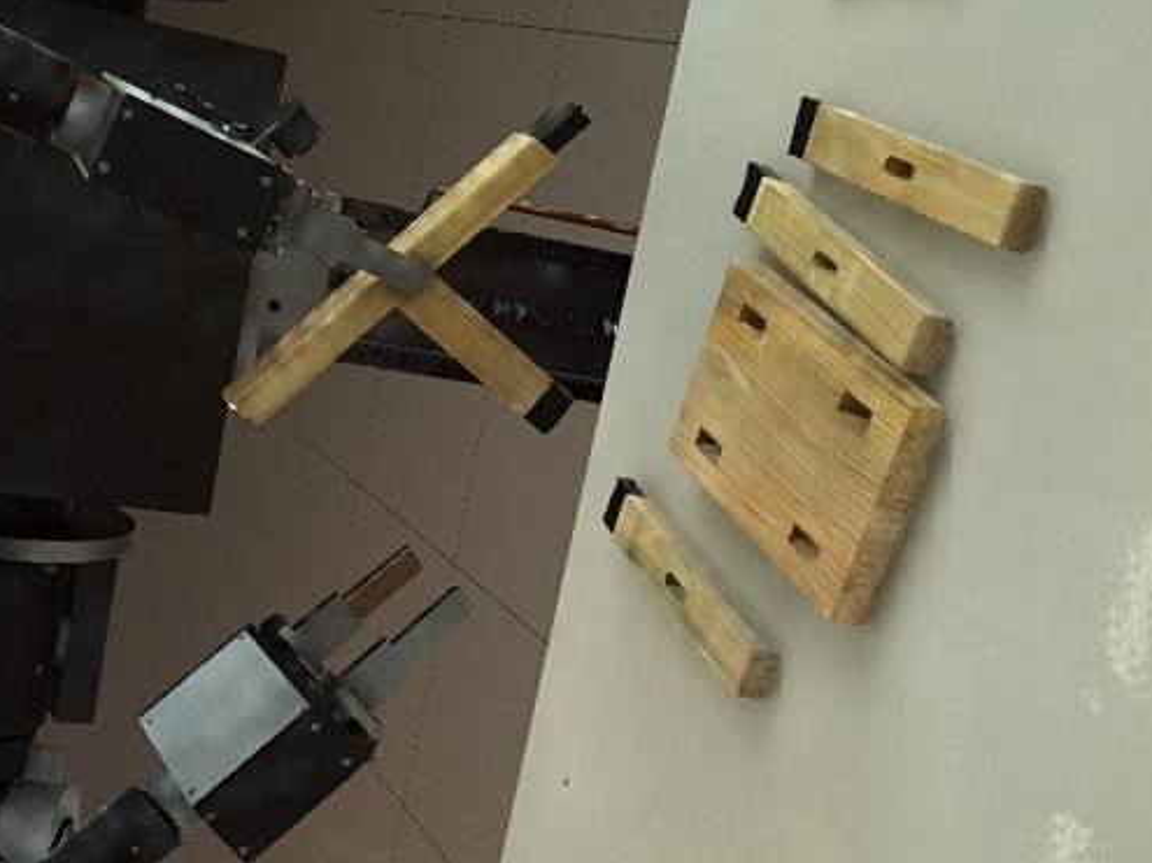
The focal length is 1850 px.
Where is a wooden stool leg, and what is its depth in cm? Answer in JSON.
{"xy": [454, 231], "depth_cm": 96.1}
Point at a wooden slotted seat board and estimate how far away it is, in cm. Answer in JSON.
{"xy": [820, 480], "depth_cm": 105.6}
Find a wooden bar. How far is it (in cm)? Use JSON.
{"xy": [424, 310], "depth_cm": 98.2}
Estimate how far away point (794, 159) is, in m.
1.162
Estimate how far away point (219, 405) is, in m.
1.315
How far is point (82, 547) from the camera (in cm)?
129.0
